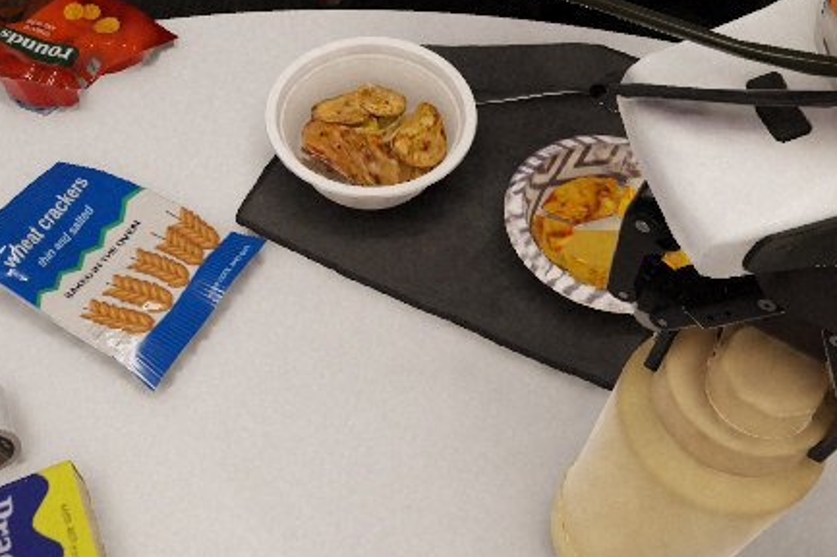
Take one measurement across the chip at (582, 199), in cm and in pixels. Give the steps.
Physical span ≈ 5.9 cm
Edges: (545, 209), (620, 190)
Span in the image = sqrt((620 - 545)^2 + (209 - 190)^2) = 77 px
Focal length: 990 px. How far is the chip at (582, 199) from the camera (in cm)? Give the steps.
Depth = focal length * physical span / span in the image = 990 * 5.9 / 77 = 75.9 cm
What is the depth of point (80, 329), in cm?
67.0
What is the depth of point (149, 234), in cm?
72.0
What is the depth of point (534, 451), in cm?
63.7
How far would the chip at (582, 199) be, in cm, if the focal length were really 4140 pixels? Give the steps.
Depth = focal length * physical span / span in the image = 4140 * 5.9 / 77 = 317.2 cm
